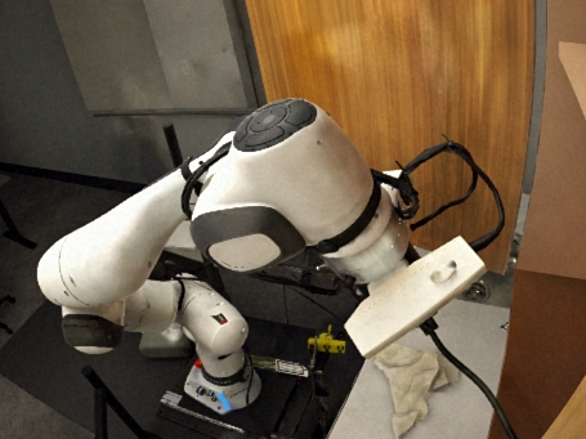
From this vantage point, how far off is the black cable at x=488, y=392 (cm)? 41 centimeters
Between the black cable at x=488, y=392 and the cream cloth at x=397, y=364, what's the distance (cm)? 70 centimeters
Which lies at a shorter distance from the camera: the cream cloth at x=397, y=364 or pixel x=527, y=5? pixel x=527, y=5
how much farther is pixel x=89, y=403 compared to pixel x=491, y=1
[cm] 73 centimeters
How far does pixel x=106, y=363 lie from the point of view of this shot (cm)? 129 centimeters
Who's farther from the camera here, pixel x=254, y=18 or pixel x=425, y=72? pixel x=254, y=18
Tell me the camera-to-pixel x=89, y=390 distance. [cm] 120 centimeters
